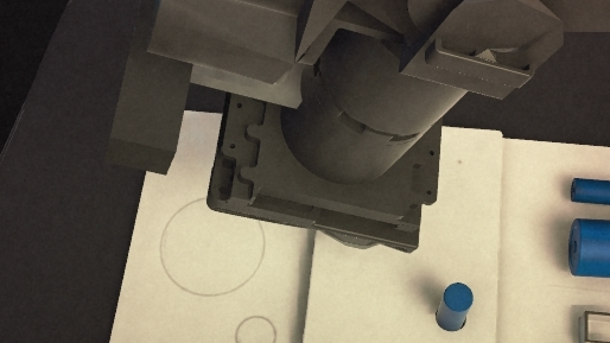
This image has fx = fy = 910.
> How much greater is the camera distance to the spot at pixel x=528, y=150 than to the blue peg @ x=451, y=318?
76 mm
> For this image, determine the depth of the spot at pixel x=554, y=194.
547 mm
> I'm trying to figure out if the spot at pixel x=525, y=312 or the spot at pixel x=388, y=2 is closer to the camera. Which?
the spot at pixel x=388, y=2
